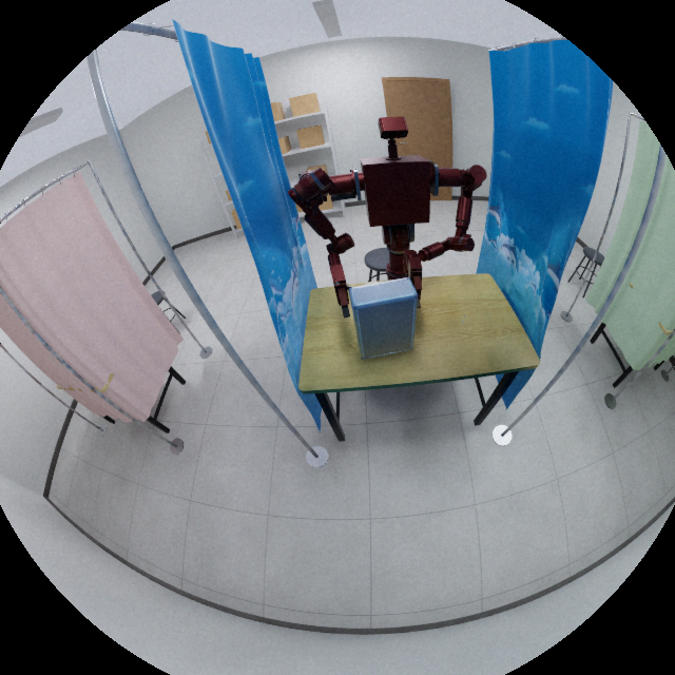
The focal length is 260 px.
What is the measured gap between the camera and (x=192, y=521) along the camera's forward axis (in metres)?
1.23

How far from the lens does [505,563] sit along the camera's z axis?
811mm

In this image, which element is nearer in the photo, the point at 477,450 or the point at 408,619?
the point at 408,619

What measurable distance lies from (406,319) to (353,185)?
625 millimetres

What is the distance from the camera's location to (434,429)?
1460 millimetres

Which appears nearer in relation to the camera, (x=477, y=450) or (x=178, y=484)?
(x=477, y=450)

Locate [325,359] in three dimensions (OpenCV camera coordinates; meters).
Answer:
(-0.048, 0.086, 1.027)

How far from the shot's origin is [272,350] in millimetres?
2106

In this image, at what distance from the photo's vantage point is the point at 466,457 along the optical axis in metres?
1.30

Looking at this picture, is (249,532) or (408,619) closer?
(408,619)

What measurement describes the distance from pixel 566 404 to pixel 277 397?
84.22 inches

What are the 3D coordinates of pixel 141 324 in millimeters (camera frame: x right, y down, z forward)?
(-1403, -95, 1494)

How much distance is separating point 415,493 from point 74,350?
2111 mm

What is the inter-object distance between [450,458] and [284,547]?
110.3 cm

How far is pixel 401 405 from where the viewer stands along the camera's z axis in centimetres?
161.2

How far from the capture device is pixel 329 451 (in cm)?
148.5

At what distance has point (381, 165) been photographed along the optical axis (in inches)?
35.05

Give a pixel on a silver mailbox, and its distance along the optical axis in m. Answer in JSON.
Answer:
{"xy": [387, 331], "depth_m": 0.888}
